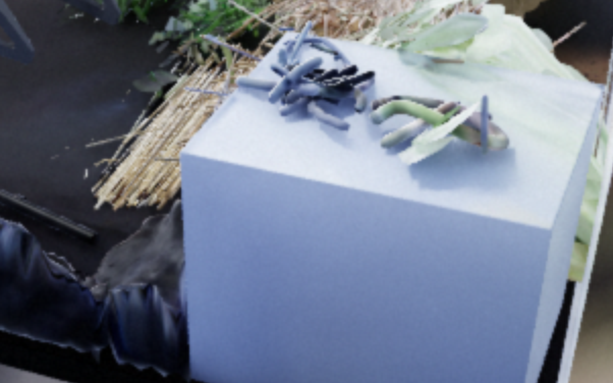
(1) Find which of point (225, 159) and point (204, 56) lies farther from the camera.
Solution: point (204, 56)
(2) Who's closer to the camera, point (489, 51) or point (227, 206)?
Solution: point (227, 206)
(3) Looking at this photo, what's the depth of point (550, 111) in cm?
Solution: 79.1
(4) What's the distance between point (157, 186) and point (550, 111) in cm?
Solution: 40.5
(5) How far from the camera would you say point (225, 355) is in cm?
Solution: 83.2
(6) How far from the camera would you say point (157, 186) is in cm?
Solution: 105.0
